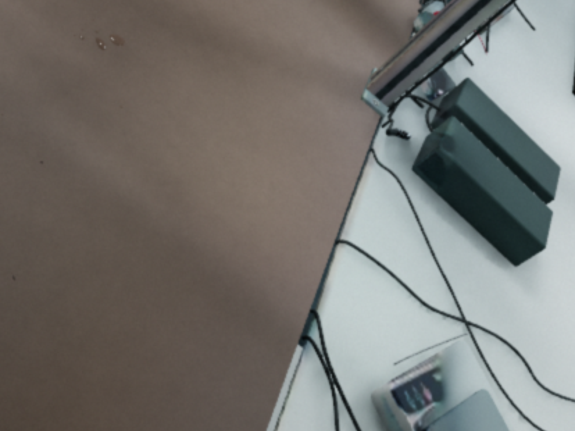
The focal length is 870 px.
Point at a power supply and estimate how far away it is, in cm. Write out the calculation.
Location: (456, 173)
Edge pixels: (426, 137), (544, 248)
Span in the image = √((544 − 426)² + (248 − 137)²) = 162 px
Physical span ≈ 21.3 cm
Distance = focal length × physical span / span in the image = 870 × 21.3 / 162 = 114.4 cm
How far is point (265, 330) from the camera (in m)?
0.833
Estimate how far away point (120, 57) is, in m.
0.909
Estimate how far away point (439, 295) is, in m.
1.037
